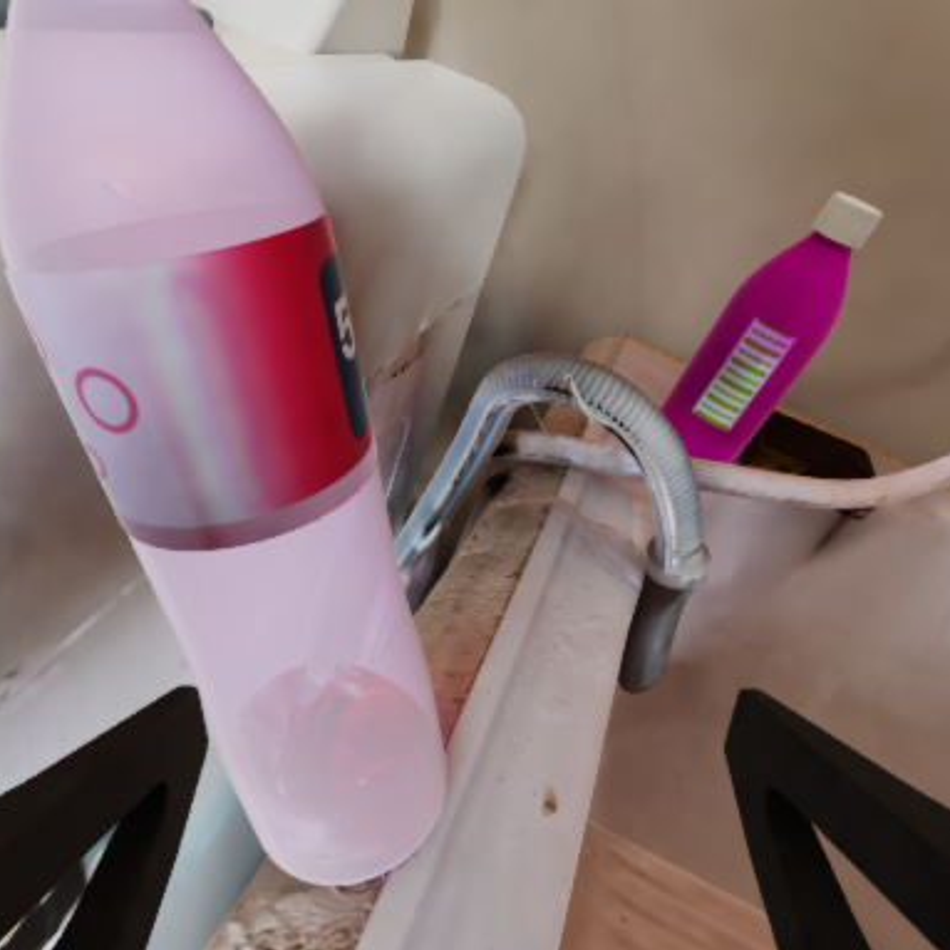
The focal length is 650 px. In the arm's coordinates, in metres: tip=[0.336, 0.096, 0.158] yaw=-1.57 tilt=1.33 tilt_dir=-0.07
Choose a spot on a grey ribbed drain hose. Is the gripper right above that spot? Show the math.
Grey ribbed drain hose: pixel (546, 383)
Spot straight below the gripper: (336, 937)
Error right in the image ≈ 0.051 m
Error up in the image ≈ 0.208 m
Image right, in the arm's axes = (cos(yaw), sin(yaw)) = (cos(-1.57), sin(-1.57)) = (0.001, -1.000)
Image up, in the arm's axes = (-sin(yaw), cos(yaw)) = (1.000, 0.001)
Move = error right · image right + error up · image up = 0.051 · (0.001, -1.000) + 0.208 · (1.000, 0.001) = (0.208, -0.051) m
Target = tip + move = (0.336, 0.096) + (0.208, -0.051) = (0.544, 0.045) m
Distance to move = √(0.208² + (-0.051)²) = 0.214 m
Lined up (within 0.02 m)? 0.214 ≥ 0.02, so no
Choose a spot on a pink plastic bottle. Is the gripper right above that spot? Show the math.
Pink plastic bottle: pixel (274, 479)
Spot straight below the gripper: (336, 937)
Error right in the image ≈ -0.042 m
Error up in the image ≈ 0.039 m
Image right, in the arm's axes = (cos(yaw), sin(yaw)) = (cos(-1.57), sin(-1.57)) = (0.001, -1.000)
Image up, in the arm's axes = (-sin(yaw), cos(yaw)) = (1.000, 0.001)
Move = error right · image right + error up · image up = -0.042 · (0.001, -1.000) + 0.039 · (1.000, 0.001) = (0.039, 0.042) m
Target = tip + move = (0.336, 0.096) + (0.039, 0.042) = (0.375, 0.138) m
Distance to move = √(0.039² + 0.042²) = 0.057 m
Lined up (within 0.02 m)? 0.057 ≥ 0.02, so no
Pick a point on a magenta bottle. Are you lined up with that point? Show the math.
Magenta bottle: pixel (780, 343)
Spot straight below the gripper: (336, 937)
Error right in the image ≈ 0.203 m
Error up in the image ≈ 0.305 m
Image right, in the arm's axes = (cos(yaw), sin(yaw)) = (cos(-1.57), sin(-1.57)) = (0.001, -1.000)
Image up, in the arm's axes = (-sin(yaw), cos(yaw)) = (1.000, 0.001)
Move = error right · image right + error up · image up = 0.203 · (0.001, -1.000) + 0.305 · (1.000, 0.001) = (0.305, -0.203) m
Target = tip + move = (0.336, 0.096) + (0.305, -0.203) = (0.641, -0.107) m
Distance to move = √(0.305² + (-0.203)²) = 0.366 m
Lined up (within 0.02 m)? 0.366 ≥ 0.02, so no
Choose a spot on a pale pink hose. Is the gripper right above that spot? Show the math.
Pale pink hose: pixel (812, 494)
Spot straight below the gripper: (336, 937)
Error right in the image ≈ 0.237 m
Error up in the image ≈ 0.240 m
Image right, in the arm's axes = (cos(yaw), sin(yaw)) = (cos(-1.57), sin(-1.57)) = (0.001, -1.000)
Image up, in the arm's axes = (-sin(yaw), cos(yaw)) = (1.000, 0.001)
Move = error right · image right + error up · image up = 0.237 · (0.001, -1.000) + 0.240 · (1.000, 0.001) = (0.240, -0.237) m
Target = tip + move = (0.336, 0.096) + (0.240, -0.237) = (0.576, -0.141) m
Distance to move = √(0.240² + (-0.237)²) = 0.337 m
Lined up (within 0.02 m)? 0.337 ≥ 0.02, so no
